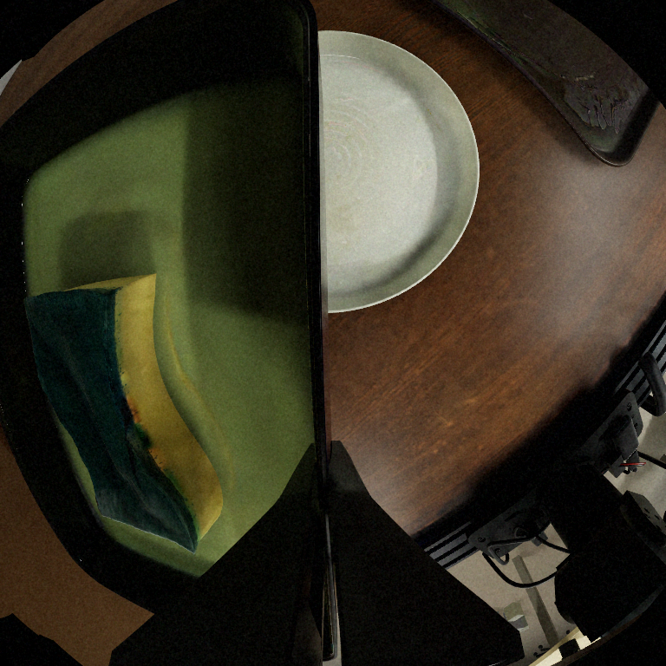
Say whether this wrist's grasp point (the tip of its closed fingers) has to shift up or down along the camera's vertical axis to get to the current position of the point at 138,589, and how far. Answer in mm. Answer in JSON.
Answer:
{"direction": "down", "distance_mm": 125}

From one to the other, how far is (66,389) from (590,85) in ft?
1.395

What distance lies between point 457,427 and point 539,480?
93 millimetres

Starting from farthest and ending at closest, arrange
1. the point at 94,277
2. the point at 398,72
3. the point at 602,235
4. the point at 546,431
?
the point at 546,431 → the point at 602,235 → the point at 398,72 → the point at 94,277

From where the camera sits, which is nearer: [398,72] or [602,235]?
[398,72]

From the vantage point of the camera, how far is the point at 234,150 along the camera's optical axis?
85mm

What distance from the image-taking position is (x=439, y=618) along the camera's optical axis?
26mm

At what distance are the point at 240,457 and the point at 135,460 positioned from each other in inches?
1.59

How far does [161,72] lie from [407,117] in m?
0.153

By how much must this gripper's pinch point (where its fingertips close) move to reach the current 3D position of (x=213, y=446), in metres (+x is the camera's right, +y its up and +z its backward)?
(-0.045, -0.004, -0.019)

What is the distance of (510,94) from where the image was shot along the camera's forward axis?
0.564 feet

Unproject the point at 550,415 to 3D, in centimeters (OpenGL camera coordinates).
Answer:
(19.7, -7.5, -23.7)

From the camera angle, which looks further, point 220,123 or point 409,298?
point 409,298

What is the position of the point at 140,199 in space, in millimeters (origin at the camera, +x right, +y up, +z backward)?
(-70, 48, -94)

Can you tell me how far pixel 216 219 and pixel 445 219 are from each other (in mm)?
142

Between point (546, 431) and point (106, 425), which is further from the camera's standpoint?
point (546, 431)

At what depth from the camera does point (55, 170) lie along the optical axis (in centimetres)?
9.8

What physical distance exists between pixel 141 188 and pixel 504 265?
8.87 inches

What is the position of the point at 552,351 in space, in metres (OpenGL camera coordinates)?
(0.182, -0.015, -0.222)

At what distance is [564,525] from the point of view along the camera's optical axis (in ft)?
0.558

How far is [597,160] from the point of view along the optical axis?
0.179 metres

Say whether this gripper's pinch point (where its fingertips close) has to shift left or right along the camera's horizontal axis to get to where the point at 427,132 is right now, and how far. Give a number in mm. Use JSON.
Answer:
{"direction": "right", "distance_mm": 62}

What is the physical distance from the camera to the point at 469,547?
257 mm

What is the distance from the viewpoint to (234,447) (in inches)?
4.40

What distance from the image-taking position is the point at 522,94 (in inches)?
6.72

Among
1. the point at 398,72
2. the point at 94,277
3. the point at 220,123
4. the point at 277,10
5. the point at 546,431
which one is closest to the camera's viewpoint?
the point at 277,10

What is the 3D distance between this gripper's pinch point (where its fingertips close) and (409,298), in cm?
14.8
